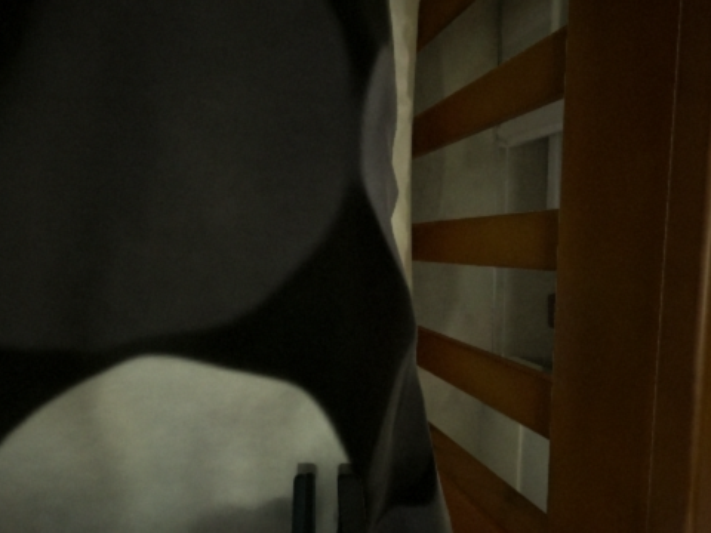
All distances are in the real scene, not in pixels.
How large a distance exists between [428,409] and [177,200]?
51.48 inches

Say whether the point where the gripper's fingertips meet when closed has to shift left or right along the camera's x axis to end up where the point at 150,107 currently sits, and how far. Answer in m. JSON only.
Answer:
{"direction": "left", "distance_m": 0.045}

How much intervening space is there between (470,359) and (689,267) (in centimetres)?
15.8

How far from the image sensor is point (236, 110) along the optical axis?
0.09m

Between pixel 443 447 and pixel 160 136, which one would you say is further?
pixel 443 447

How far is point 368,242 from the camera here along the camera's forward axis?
9.5 centimetres

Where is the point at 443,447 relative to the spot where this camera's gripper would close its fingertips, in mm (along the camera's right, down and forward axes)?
(84, 93, 215)

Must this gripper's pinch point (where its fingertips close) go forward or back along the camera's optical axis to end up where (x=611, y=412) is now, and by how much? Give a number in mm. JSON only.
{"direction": "forward", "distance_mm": 78}

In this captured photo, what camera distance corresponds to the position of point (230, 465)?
10.1 centimetres

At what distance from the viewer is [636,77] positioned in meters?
0.17

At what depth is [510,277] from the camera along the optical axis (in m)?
1.37

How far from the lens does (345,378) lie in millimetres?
100

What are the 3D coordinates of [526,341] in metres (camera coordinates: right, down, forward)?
(0.640, 0.288, 1.423)

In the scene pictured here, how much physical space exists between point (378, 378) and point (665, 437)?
4.68 inches

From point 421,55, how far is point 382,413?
1.28 m

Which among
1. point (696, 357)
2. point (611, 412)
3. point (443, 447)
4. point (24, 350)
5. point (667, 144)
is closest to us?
point (24, 350)

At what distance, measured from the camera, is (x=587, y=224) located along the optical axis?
0.624ft

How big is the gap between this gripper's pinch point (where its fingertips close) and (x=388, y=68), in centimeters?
13.7

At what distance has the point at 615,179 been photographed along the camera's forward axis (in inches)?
7.03

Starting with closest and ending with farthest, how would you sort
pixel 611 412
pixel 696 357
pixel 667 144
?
1. pixel 696 357
2. pixel 667 144
3. pixel 611 412

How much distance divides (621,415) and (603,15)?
0.19 metres

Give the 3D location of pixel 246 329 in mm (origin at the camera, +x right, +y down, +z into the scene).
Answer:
(-29, 17, 88)

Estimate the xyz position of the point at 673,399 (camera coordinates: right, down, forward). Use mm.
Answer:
(114, 49, 143)

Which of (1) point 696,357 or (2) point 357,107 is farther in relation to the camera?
(1) point 696,357

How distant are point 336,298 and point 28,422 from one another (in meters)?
0.08

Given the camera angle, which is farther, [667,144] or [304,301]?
[667,144]

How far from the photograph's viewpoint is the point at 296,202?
89mm
